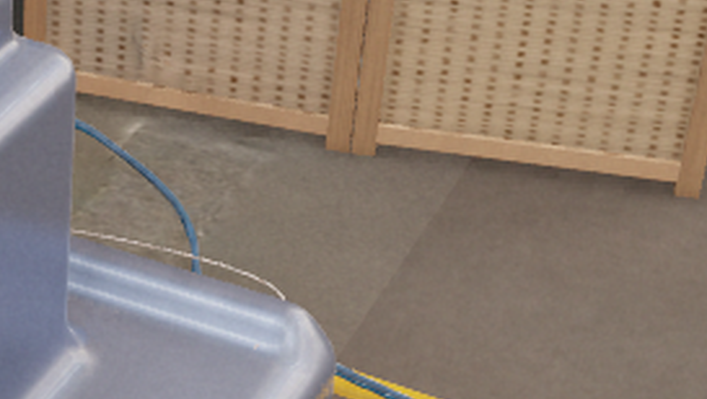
the spot at pixel (x=146, y=34) distance to camera (m) = 2.92
the spot at pixel (x=102, y=73) distance to camera (m) = 2.96
the spot at pixel (x=42, y=11) distance to camera (m) = 2.91
the spot at pixel (x=221, y=317) distance to camera (m) = 1.90
the spot at pixel (x=423, y=133) distance to camera (m) = 2.92
the spot at pixel (x=55, y=185) distance to camera (m) = 1.70
viewer distance to the spot at pixel (x=164, y=332) (m) = 1.88
